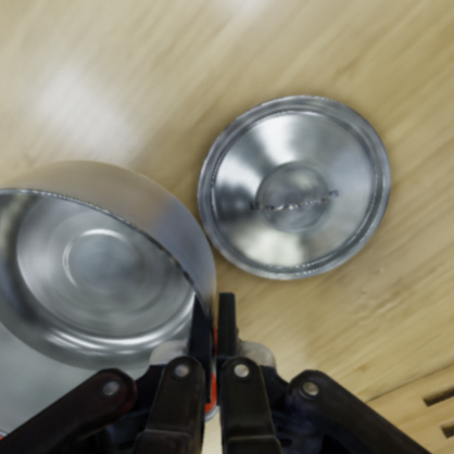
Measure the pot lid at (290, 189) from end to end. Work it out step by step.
True size ≈ 12.1 cm
Edge pixels: (224, 257), (363, 117)
Size in the image = sqrt((363 - 224)^2 + (257 - 117)^2) = 197 px
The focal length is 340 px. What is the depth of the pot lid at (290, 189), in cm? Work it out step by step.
Distance from the camera = focal length * true size / size in the image = 340 * 12.1 / 197 = 20.9 cm
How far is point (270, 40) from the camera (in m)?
0.183
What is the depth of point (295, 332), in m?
0.264
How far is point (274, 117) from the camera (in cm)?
19.6
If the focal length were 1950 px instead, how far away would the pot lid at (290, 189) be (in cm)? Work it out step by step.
Distance from the camera = focal length * true size / size in the image = 1950 * 12.1 / 197 = 119.8 cm
